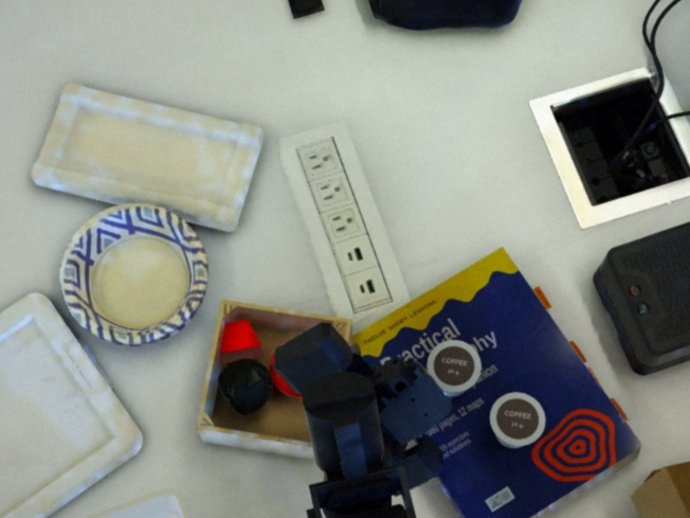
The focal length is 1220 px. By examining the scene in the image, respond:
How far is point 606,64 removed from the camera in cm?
136.6

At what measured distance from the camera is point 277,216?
51.48 inches

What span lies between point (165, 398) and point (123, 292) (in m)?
0.123

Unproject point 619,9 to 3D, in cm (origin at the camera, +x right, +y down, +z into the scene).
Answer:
(31.2, -28.4, 139.0)

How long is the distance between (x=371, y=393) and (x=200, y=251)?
36.6 cm

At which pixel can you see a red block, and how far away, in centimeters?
(242, 345), 121.5 centimeters

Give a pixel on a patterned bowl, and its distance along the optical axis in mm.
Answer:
[140, 285], 1280 mm

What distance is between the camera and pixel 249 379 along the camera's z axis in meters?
1.195

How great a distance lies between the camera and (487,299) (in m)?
1.226

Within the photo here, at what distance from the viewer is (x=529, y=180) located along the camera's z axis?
4.328 ft

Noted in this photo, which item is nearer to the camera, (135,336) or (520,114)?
(135,336)

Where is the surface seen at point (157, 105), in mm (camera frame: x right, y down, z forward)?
(-204, -167, 1329)

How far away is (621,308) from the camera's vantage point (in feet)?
3.988

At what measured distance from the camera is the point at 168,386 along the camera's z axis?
1246 mm

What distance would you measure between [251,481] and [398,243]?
0.293m

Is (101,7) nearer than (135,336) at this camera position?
No

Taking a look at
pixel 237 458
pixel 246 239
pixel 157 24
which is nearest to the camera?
pixel 237 458

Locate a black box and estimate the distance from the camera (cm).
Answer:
(679, 270), 120.7 cm

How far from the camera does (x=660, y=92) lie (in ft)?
4.390

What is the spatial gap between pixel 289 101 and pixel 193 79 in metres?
0.111
